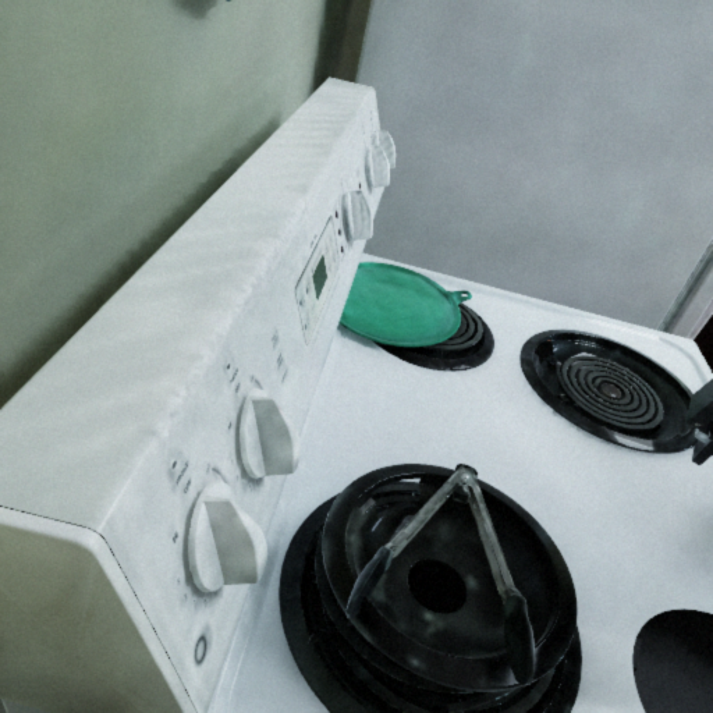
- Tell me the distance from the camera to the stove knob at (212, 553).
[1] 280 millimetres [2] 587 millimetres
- [1] 280 millimetres
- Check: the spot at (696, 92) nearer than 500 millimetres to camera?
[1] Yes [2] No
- [2] No
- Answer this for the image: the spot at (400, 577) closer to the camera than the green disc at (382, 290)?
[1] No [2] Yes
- [2] Yes
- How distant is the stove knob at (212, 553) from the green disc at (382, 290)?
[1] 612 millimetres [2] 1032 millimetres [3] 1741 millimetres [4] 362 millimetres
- [1] 612 millimetres
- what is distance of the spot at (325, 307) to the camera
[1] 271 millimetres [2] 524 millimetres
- [2] 524 millimetres
